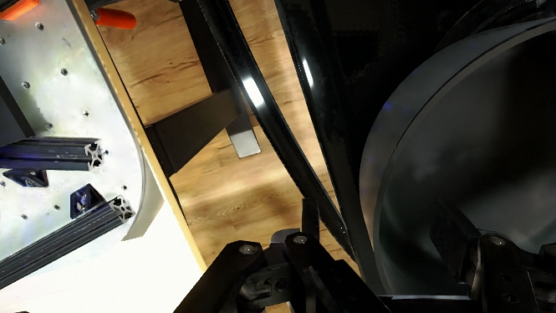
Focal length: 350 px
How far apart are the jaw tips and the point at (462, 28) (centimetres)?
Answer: 13.8 cm.
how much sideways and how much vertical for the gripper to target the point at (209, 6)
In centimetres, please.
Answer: Left: 11.0 cm; up: 10.7 cm.
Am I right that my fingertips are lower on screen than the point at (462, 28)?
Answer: Yes.
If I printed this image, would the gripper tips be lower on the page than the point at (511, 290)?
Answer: No.
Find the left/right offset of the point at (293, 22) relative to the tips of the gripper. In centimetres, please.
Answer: Left: 4.1 cm.
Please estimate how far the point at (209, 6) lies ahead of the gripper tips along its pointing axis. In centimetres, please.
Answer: 15.0 cm.
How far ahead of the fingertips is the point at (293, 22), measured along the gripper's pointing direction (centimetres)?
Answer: 8.1 cm.
